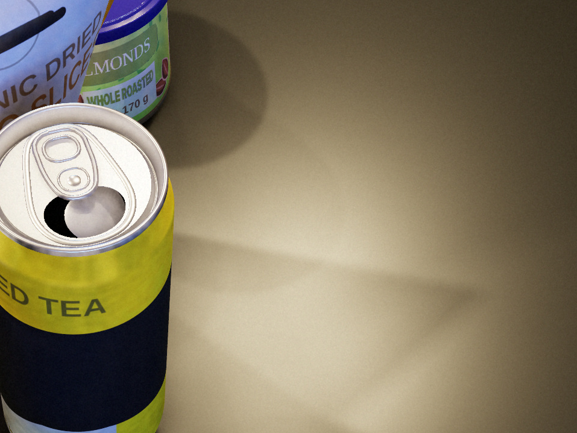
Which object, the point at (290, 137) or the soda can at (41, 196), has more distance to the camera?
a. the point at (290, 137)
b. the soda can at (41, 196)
a
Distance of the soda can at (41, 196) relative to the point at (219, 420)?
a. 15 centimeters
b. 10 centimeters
a
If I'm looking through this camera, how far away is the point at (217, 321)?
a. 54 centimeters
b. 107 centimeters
a
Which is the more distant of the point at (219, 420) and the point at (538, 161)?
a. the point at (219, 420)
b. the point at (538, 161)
b
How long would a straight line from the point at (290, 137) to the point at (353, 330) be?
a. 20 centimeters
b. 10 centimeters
b
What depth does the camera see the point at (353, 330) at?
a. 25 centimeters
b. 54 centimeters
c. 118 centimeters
b
